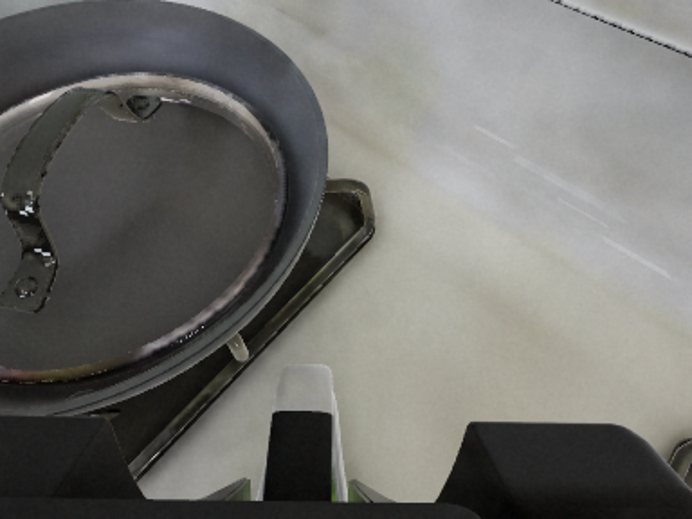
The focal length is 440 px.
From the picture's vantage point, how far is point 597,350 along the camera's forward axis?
0.230m

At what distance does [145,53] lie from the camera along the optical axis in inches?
9.22

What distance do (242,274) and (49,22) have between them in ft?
0.580

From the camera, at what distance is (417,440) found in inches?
8.04

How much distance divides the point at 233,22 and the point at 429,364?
19.3 cm

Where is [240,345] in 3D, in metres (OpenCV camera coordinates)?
(-0.047, 0.038, 0.194)

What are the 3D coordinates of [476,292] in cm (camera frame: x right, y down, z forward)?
(6.9, 1.8, 24.2)

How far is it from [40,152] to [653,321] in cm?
28.7

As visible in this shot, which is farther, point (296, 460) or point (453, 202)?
point (453, 202)

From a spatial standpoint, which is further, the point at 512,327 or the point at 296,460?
the point at 512,327

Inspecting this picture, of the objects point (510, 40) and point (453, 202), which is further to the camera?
point (453, 202)

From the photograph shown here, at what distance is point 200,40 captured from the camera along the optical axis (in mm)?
228

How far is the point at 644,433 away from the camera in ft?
0.696

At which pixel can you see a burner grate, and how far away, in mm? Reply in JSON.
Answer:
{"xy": [249, 350], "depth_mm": 210}

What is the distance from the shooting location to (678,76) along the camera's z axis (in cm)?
18.7

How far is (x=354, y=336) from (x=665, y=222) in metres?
0.165

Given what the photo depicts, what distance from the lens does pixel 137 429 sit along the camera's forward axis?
0.195 meters

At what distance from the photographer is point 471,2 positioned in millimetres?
217
